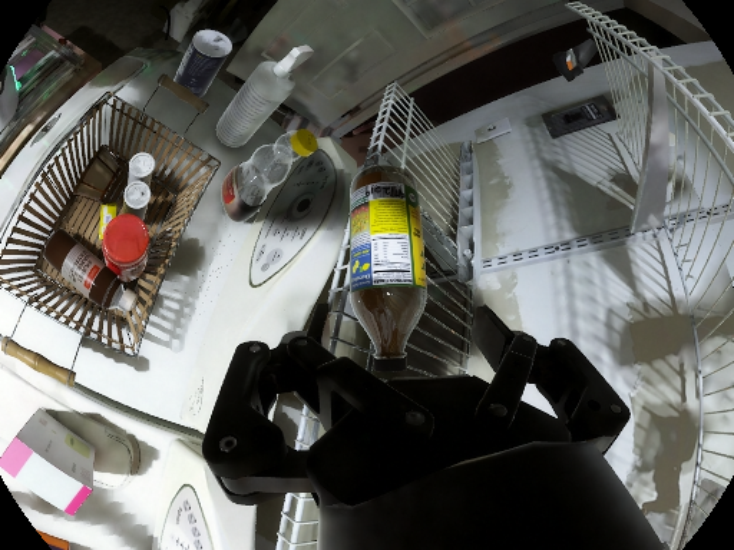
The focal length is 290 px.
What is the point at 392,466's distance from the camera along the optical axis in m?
0.061

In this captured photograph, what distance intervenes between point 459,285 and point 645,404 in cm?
42.1

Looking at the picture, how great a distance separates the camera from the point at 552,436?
2.57 inches

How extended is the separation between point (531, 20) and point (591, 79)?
2.737ft

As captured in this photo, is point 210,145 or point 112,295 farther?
point 210,145

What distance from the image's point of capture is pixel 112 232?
24.9 cm

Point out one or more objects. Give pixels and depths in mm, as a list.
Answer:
- white bottle [234,122]: 454 mm
- brown bottle [62,249]: 231 mm
- slatted basket [59,371]: 168 mm

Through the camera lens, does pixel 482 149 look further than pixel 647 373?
Yes

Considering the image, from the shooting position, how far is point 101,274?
0.271 metres

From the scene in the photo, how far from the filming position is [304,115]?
1.680 meters

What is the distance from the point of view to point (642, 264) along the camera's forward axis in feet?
1.038

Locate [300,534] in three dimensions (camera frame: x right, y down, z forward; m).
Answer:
(-0.170, 0.665, 0.510)

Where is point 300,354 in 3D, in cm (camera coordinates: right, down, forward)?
(-2.5, 2.9, 10.2)

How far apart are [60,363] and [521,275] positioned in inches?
31.07

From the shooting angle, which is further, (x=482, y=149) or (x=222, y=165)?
(x=482, y=149)

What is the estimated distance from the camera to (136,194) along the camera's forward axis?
303 mm

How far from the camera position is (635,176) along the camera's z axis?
361 millimetres

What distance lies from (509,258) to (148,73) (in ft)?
2.766
